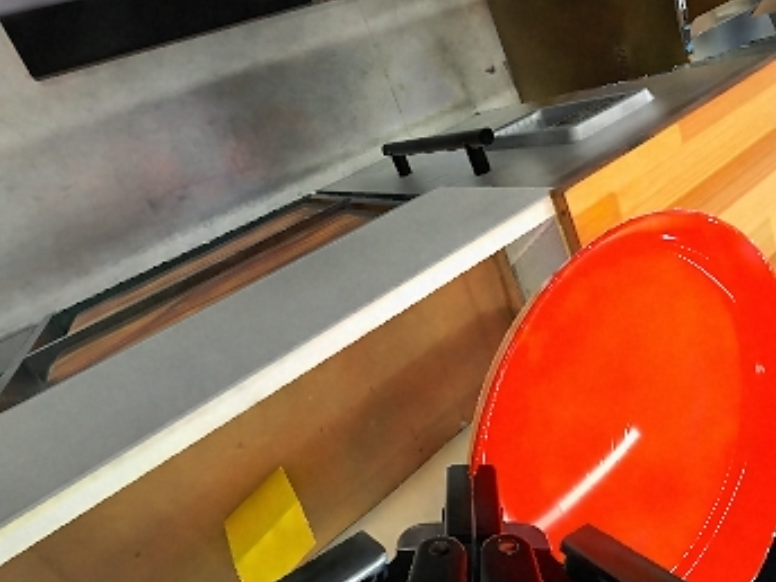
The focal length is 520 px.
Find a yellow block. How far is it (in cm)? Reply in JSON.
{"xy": [256, 549], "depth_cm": 25.8}
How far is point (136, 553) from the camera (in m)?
0.263
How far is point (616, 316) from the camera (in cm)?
20.6
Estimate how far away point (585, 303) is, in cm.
19.9
